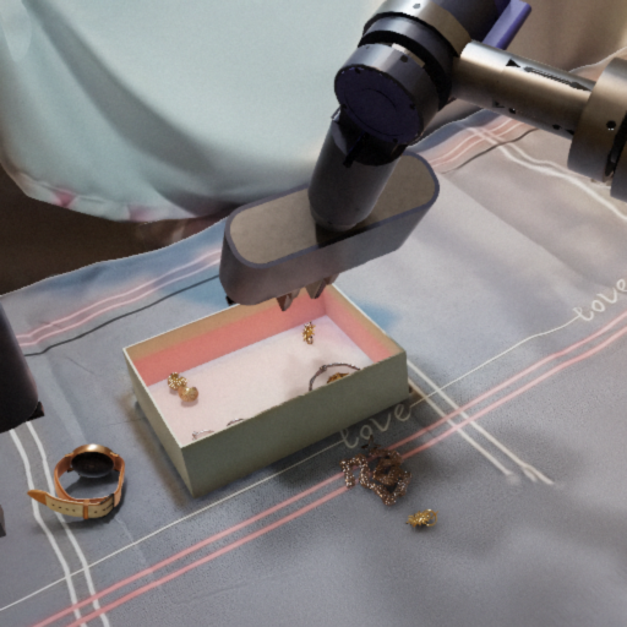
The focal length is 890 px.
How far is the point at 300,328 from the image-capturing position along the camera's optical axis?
85.5 cm

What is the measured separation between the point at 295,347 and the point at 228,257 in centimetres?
23.4

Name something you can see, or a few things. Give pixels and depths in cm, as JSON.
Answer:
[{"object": "watch", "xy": [97, 461], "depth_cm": 71.7}]

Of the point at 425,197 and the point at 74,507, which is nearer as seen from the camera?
the point at 425,197

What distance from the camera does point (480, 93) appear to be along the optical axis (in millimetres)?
474

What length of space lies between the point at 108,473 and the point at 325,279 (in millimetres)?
240

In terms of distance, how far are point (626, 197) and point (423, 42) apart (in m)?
0.132

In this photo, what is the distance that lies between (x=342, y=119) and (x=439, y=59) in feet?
0.229

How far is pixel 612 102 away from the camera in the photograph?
430mm

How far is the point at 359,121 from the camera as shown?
504mm

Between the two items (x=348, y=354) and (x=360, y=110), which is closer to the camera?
(x=360, y=110)

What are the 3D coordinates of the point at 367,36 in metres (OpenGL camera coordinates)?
(0.030, 0.152, -0.484)

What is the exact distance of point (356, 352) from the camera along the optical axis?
2.674 feet

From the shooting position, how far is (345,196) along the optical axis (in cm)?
55.3

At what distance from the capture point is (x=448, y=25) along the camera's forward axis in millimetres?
470

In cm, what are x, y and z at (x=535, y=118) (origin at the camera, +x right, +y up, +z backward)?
(11.7, 10.2, -46.5)

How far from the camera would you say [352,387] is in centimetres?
72.0
